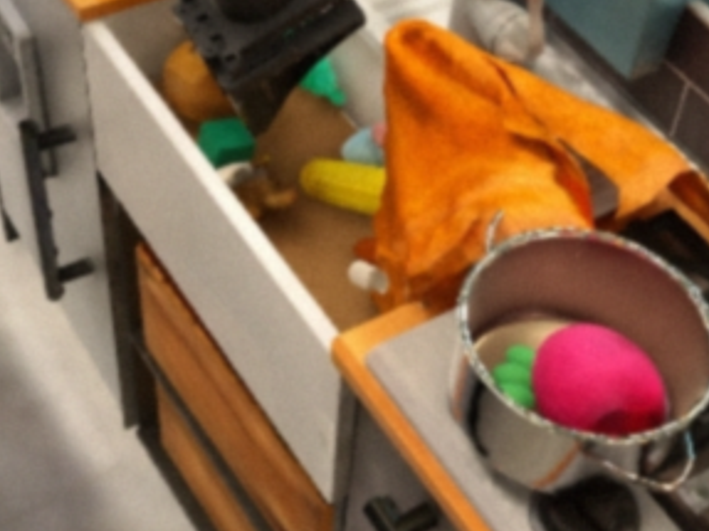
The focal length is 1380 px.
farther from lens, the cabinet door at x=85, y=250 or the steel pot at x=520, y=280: The cabinet door
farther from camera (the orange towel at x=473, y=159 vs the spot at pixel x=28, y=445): The spot at pixel x=28, y=445
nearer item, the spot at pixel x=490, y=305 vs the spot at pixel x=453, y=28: The spot at pixel x=490, y=305
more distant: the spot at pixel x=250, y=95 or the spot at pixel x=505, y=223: The spot at pixel x=250, y=95
